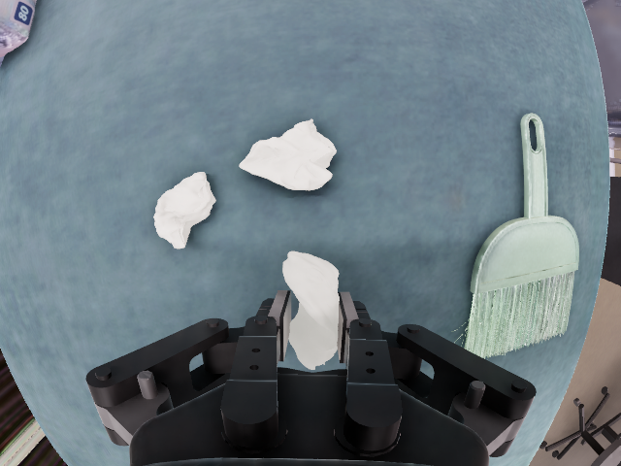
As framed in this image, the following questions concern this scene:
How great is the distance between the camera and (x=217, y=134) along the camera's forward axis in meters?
0.175

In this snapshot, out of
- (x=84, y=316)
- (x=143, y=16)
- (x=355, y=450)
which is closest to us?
(x=355, y=450)

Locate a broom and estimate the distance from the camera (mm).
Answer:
[541, 256], 184 mm

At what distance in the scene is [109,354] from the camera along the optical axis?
0.674 ft

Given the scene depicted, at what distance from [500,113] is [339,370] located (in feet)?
0.659

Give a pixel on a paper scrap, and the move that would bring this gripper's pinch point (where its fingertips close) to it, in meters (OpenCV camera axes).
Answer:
(310, 271), offset (-0.001, -0.024, -0.012)

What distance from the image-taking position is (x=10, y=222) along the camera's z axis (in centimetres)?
18.3

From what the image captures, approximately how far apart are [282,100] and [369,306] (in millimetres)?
146

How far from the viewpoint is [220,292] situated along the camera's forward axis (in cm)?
19.4

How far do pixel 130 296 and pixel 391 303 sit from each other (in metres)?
0.193

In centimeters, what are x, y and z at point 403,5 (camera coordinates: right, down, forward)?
(6.4, -15.8, 15.8)

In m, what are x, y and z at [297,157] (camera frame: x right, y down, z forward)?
(-0.007, -0.041, 0.160)

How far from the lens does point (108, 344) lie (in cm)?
20.3

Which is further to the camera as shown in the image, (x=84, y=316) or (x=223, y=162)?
(x=84, y=316)

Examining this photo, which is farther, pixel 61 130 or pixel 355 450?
pixel 61 130

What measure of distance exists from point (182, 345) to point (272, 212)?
110 mm

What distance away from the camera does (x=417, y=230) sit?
0.187 meters

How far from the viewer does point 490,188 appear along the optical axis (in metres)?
0.182

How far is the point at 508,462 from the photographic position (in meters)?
0.244
